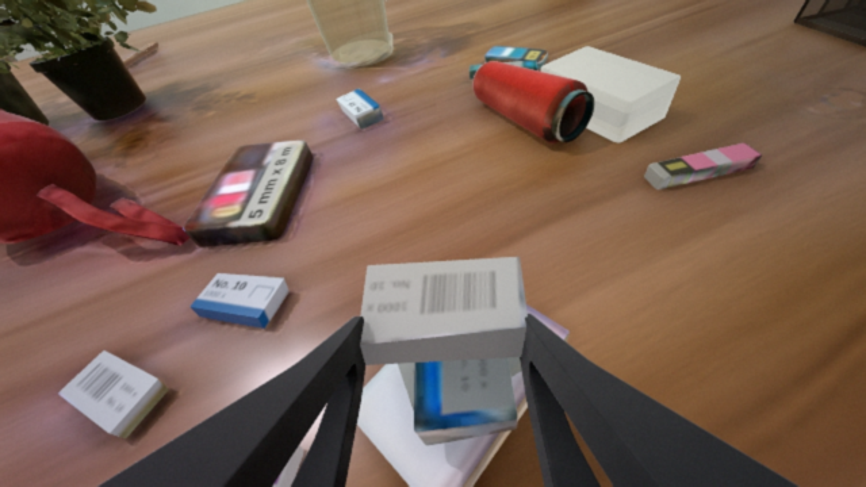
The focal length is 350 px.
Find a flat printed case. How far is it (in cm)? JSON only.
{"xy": [259, 196], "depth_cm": 28.0}
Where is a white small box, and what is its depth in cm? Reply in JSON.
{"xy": [121, 390], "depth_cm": 19.1}
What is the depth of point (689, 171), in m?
0.24
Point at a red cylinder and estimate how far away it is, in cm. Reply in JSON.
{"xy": [568, 100], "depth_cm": 26.8}
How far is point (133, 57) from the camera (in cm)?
61.1
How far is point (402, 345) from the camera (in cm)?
10.7
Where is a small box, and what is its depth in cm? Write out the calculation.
Position in the image: (406, 313)
Endpoints: (440, 261), (445, 360)
Apparent size = sqrt((445 - 440)^2 + (360 - 261)^2) = 99 px
Real size ≈ 3.4 cm
Distance from the camera = focal length * real size / apparent size = 350 * 3.4 / 99 = 12.0 cm
